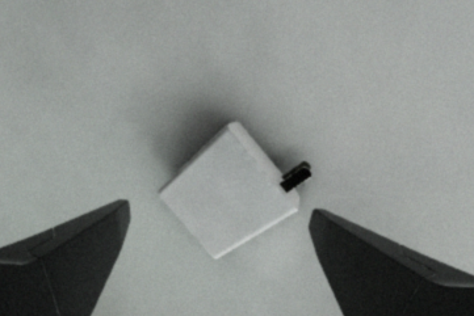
The real width of the white charger is roughly sixty-five millimetres.
By my estimate, the white charger is one hundred thirty-eight millimetres from the camera.
